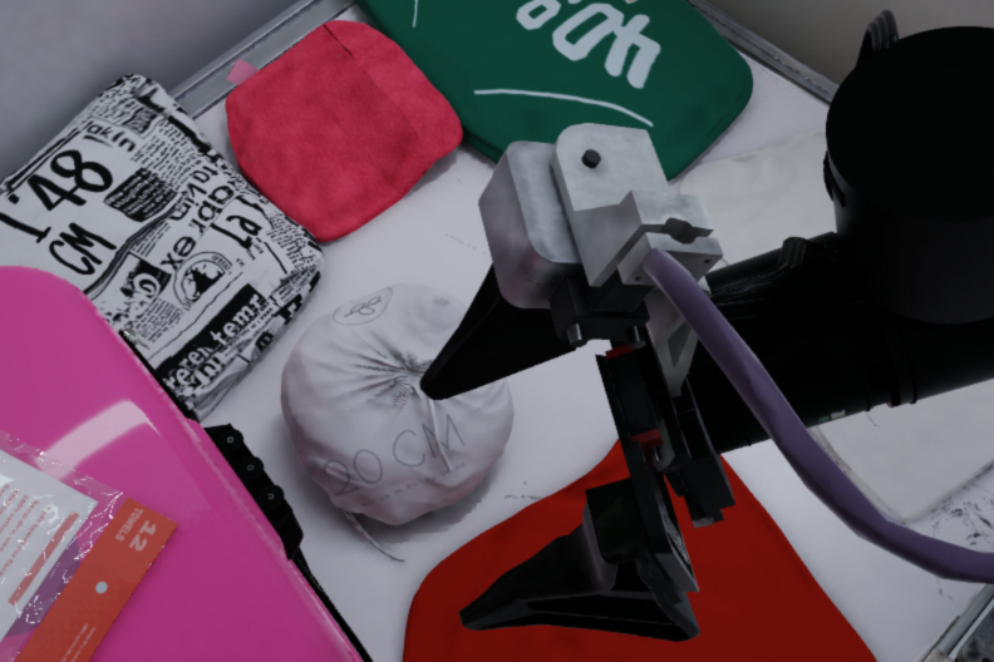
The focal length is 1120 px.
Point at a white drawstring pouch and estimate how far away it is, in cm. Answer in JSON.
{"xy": [358, 420], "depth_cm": 73.2}
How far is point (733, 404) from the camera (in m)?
0.34
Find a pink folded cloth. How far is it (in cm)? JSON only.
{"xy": [311, 154], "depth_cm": 94.0}
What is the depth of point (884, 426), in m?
0.79
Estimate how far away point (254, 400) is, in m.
0.84
